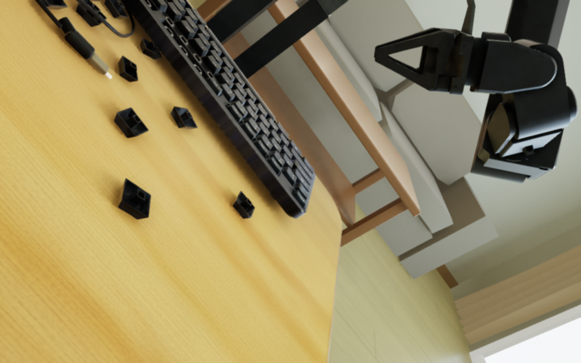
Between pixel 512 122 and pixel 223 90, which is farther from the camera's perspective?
pixel 512 122

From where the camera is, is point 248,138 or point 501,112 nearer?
point 248,138

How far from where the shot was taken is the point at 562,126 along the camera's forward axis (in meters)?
0.562

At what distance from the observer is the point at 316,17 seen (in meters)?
0.964

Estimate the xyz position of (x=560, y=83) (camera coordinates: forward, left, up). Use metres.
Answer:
(0.536, -0.309, 0.112)

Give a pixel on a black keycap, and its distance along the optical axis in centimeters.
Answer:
(151, 52), 36.8 centimeters

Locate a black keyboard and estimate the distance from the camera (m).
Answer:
(226, 94), 0.409 m

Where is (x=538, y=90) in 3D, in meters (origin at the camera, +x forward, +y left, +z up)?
(0.542, -0.287, 0.105)

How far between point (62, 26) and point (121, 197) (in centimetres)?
12.2

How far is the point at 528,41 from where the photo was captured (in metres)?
0.551

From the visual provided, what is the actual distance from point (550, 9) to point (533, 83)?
0.321 metres

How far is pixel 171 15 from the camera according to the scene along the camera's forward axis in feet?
1.348

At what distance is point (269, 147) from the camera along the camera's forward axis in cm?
42.4

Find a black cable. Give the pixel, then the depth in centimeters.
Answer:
(84, 51), 28.9 centimeters

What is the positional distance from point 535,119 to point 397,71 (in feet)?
0.566

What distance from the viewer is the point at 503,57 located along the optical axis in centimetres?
52.5

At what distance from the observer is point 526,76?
529 mm

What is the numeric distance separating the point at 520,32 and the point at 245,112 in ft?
1.906

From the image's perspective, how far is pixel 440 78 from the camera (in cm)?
54.6

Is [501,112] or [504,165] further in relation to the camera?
[504,165]
